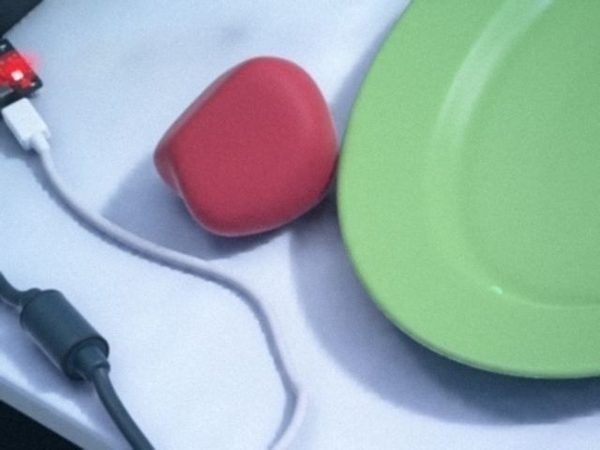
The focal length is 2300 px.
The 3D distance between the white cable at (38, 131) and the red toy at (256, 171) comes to 9.9 centimeters.
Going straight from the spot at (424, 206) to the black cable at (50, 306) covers 11.4 centimeters.
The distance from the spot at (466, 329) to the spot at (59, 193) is 16.2 centimeters.
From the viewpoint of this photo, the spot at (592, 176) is 67.6 centimeters away.
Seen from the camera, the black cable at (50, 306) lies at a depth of 67.5 centimeters.
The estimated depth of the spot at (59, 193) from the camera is 72.7 centimeters.
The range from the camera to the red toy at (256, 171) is 67.6 centimeters.
